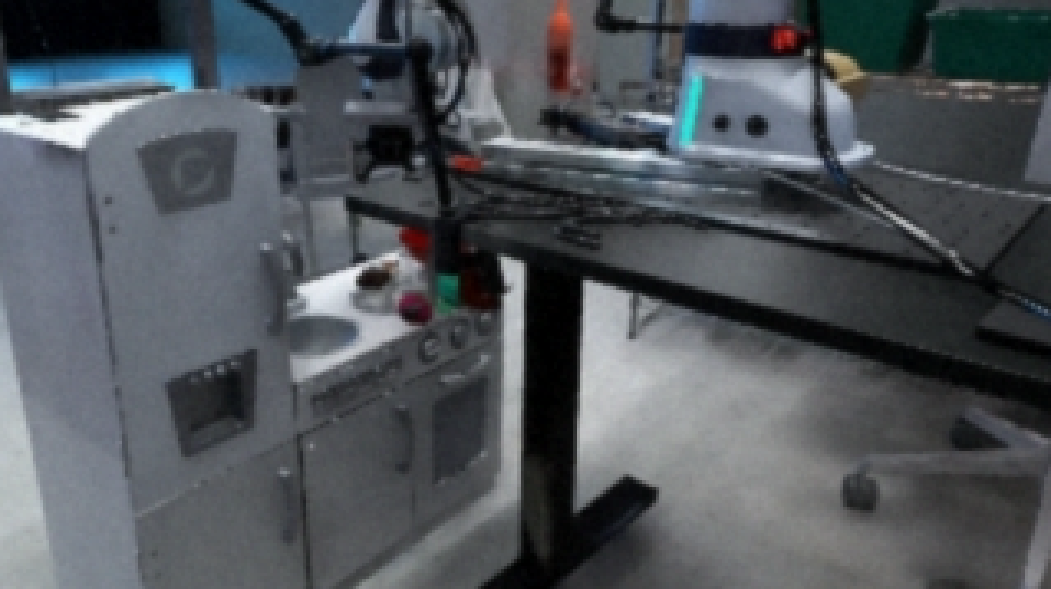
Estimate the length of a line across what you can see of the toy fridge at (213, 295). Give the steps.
True span: about 22.8 cm
Endpoints: (105, 309), (286, 286)
Span in pixels = sqrt((286 - 105)^2 + (309 - 286)^2) = 182 px
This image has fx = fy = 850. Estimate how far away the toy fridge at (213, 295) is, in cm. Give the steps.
Depth = focal length * true span / span in pixels = 850 * 22.8 / 182 = 106.5 cm
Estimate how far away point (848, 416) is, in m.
1.979
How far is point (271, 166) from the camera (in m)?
1.103
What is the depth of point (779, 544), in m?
1.544
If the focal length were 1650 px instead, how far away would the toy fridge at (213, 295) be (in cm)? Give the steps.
Depth = focal length * true span / span in pixels = 1650 * 22.8 / 182 = 206.7 cm
